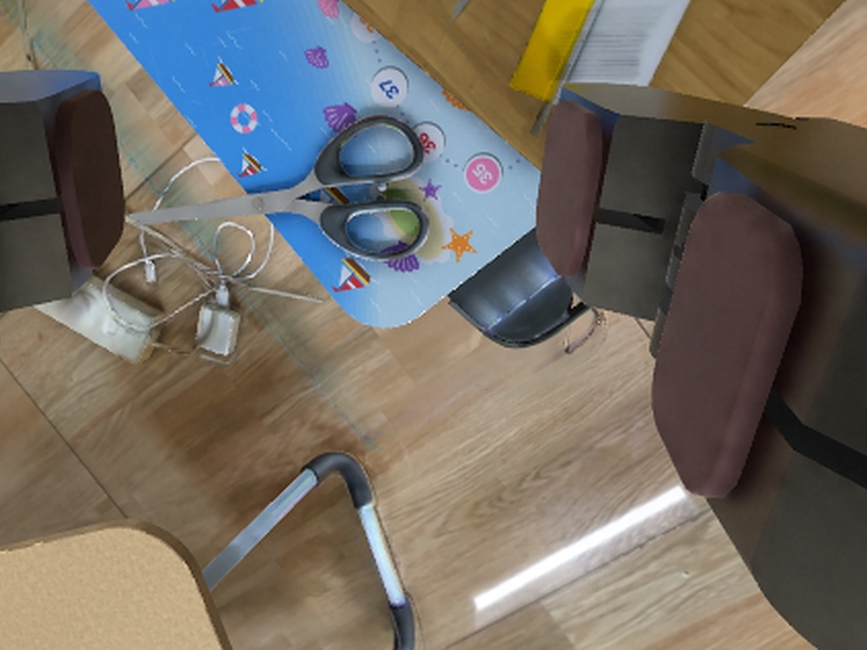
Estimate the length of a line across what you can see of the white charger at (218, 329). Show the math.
Actual size: about 4.5 cm
Edge pixels: (215, 351), (222, 310)
Size in the image = sqrt((222 - 215)^2 + (351 - 310)^2) = 42 px
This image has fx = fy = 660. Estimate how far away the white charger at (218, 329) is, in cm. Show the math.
Depth = focal length * actual size / size in the image = 660 * 4.5 / 42 = 70.7 cm
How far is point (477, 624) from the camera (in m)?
0.74
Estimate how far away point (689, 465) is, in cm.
7.0
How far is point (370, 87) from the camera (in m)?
0.36
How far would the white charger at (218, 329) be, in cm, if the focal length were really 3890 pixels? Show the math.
Depth = focal length * actual size / size in the image = 3890 * 4.5 / 42 = 416.8 cm
